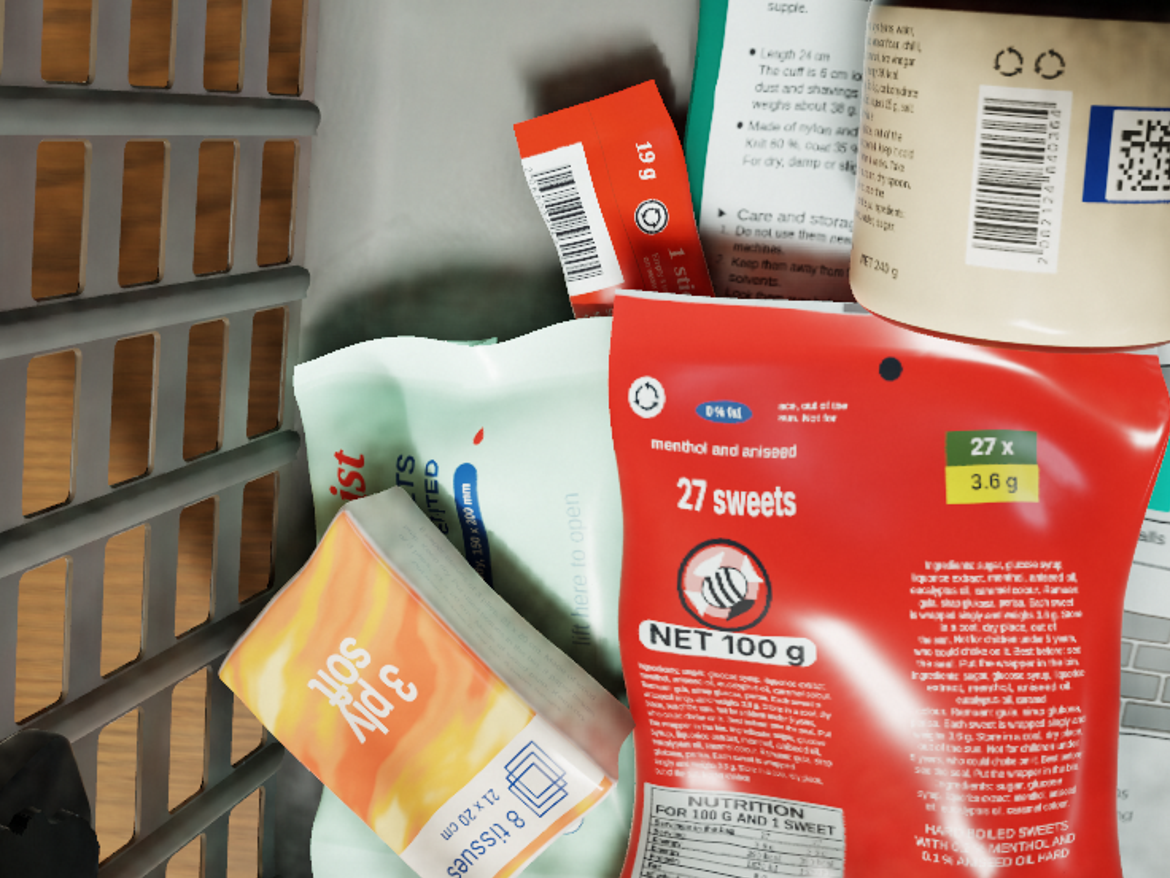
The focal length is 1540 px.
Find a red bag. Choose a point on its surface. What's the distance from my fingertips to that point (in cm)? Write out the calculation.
Where the fingertips would meet: pixel (764, 811), depth ≈ 10.8 cm
Red bag: pixel (876, 503), depth ≈ 30.0 cm
Forward = object depth - fingertip depth = 30.0 - 10.8 = 19.2 cm
Right of the fingertips ≈ 2.5 cm
Down from the fingertips ≈ 1.1 cm
Straight-line distance = √(forward² + right² + down²) = √(19.2² + 2.5² + 1.1²) = 19.4 cm
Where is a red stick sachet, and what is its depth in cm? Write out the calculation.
Pixel: (614, 226)
Opposite edges: (550, 231), (689, 186)
Apparent span = √((689 - 550)² + (231 - 186)²) = 146 px
True span ≈ 3.1 cm
Depth = focal length · true span / apparent span = 1540 · 3.1 / 146 = 32.7 cm
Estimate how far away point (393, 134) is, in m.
0.347
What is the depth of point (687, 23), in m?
0.336
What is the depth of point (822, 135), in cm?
32.2
